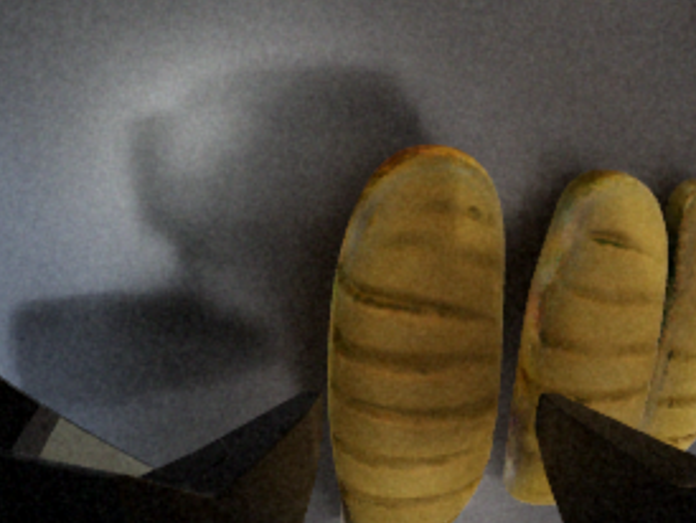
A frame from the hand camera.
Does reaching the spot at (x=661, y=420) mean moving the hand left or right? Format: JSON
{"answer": "right"}
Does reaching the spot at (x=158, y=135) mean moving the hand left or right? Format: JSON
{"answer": "left"}
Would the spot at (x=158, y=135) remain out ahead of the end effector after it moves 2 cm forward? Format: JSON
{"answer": false}
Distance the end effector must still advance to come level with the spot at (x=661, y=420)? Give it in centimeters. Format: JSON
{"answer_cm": 4.7}
